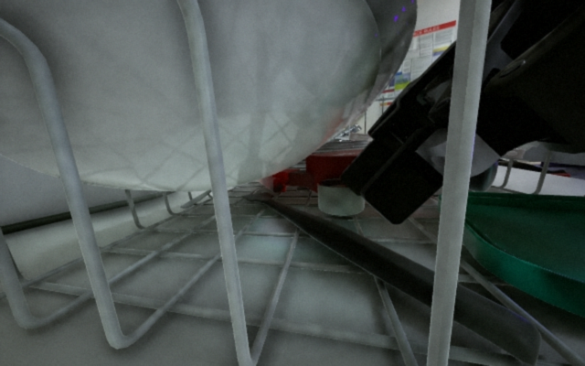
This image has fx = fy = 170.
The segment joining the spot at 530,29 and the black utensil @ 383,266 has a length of four inches.
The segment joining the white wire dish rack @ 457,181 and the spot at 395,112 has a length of four inches.
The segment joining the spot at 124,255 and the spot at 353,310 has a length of six inches.
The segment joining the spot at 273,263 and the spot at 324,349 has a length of two inches.
